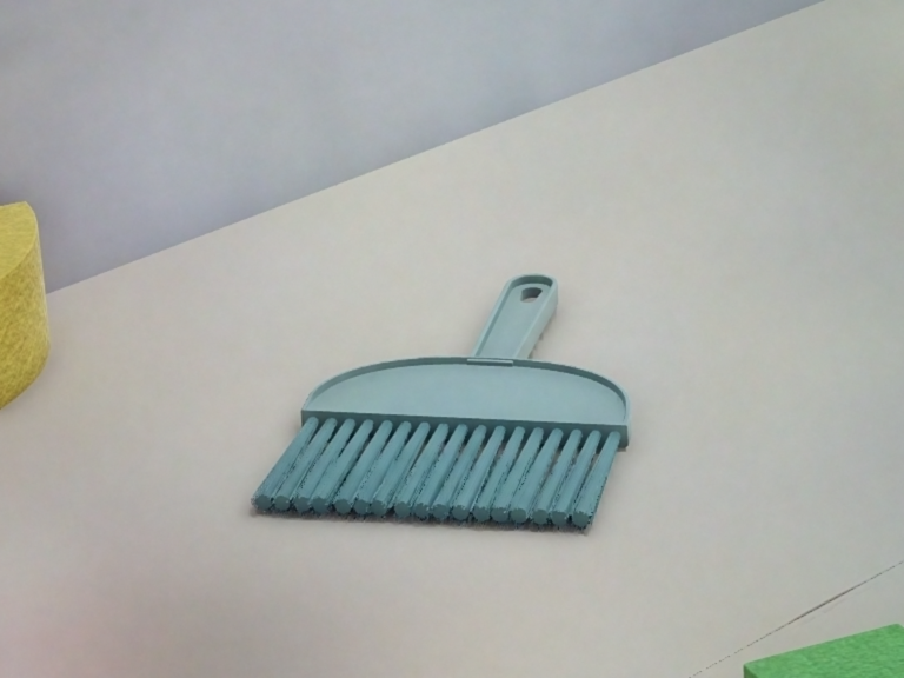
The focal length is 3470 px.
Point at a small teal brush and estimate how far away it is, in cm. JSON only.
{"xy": [565, 396], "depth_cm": 123.7}
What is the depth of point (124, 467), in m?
1.224
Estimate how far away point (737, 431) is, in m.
1.225
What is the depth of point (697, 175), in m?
1.460
